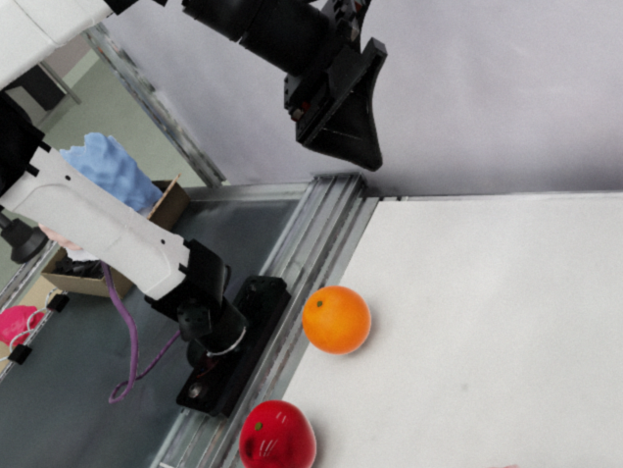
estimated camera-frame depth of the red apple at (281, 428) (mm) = 566
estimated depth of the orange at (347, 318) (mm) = 635
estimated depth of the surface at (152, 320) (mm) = 910
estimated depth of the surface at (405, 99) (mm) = 760
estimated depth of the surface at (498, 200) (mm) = 724
